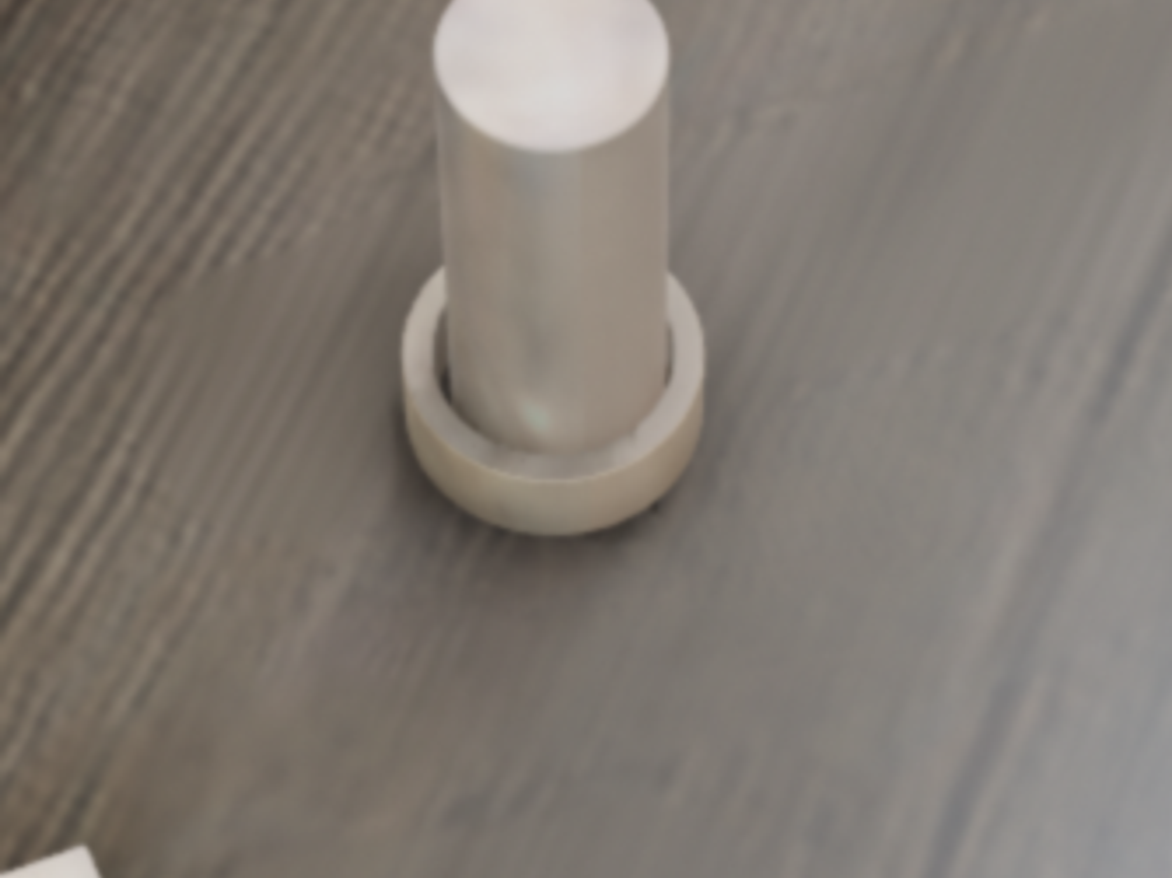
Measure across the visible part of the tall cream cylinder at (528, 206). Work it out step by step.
True size: about 2.9 cm
Opposite edges: (440, 206), (667, 206)
Size in the image = 667 - 440 = 227 px
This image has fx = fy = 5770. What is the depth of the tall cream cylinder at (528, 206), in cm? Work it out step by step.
Depth = focal length * true size / size in the image = 5770 * 2.9 / 227 = 73.7 cm
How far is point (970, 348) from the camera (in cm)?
81.1
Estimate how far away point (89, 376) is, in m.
0.798
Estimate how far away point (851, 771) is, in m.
0.779
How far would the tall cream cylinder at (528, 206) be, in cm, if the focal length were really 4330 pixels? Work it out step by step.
Depth = focal length * true size / size in the image = 4330 * 2.9 / 227 = 55.3 cm
